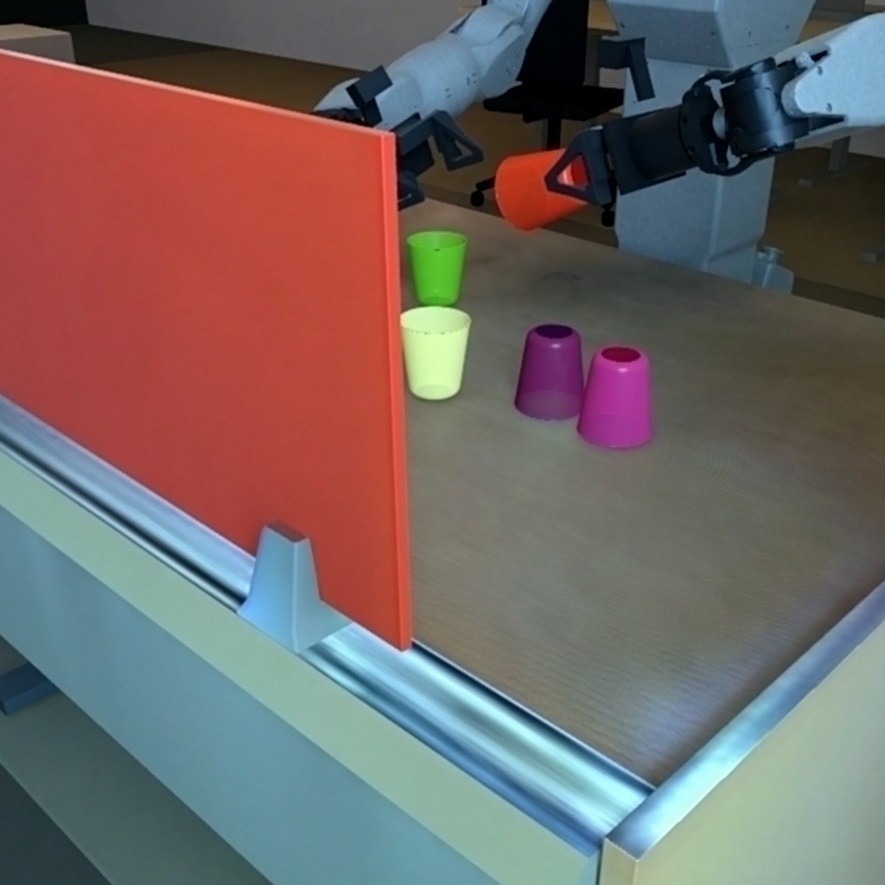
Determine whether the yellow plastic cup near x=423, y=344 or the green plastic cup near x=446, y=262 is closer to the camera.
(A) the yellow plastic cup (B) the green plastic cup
(A)
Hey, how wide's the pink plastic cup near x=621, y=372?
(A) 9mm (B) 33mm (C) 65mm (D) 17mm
(C)
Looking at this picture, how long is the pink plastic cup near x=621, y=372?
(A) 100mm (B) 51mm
(A)
